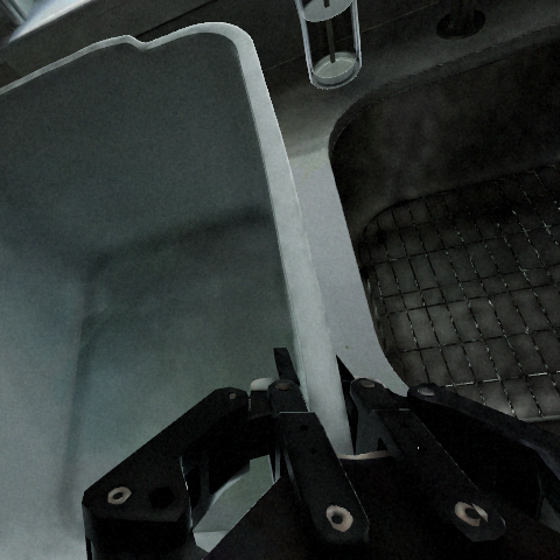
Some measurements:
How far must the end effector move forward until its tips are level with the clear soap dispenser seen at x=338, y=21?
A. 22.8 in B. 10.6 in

B

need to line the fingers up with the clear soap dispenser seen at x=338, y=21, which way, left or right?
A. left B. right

B

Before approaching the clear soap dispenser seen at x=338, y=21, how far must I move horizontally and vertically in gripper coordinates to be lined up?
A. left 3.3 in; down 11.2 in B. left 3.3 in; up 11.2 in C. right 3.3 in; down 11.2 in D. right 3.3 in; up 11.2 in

D

